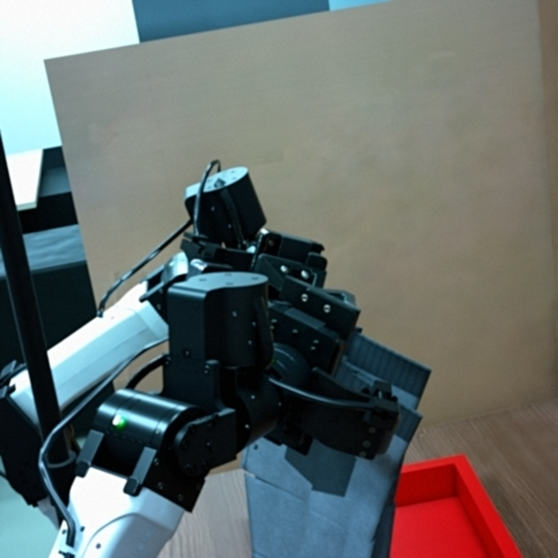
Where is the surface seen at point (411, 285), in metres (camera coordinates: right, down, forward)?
(0.223, 0.011, 1.803)

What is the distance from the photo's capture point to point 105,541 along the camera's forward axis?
0.669 metres

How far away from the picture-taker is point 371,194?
1.740m

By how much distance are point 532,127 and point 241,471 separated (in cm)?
75.8

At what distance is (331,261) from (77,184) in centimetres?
42.8

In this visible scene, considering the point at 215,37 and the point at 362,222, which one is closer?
the point at 215,37

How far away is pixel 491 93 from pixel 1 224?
1.073 meters

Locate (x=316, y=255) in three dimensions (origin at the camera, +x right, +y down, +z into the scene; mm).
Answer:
(36, -23, 1027)

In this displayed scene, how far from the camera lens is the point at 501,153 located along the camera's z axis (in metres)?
1.758

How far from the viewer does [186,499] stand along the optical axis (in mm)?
706

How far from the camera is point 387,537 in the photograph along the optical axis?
1.021 m

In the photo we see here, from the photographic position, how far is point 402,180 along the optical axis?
1741 mm

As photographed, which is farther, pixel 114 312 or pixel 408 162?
pixel 408 162

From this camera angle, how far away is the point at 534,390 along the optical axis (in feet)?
6.266

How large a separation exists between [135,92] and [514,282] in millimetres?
717

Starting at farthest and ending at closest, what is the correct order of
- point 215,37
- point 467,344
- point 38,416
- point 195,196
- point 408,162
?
point 467,344 > point 408,162 > point 215,37 > point 195,196 > point 38,416

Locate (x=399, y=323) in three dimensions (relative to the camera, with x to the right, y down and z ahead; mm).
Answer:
(204, 76, 1821)

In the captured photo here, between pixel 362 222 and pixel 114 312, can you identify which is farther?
pixel 362 222

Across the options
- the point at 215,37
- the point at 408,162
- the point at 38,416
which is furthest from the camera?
the point at 408,162

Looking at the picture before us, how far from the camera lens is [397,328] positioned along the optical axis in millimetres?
1823

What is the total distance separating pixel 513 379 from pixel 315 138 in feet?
1.879

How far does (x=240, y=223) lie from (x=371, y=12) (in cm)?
69.3

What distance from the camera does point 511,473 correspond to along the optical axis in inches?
67.67
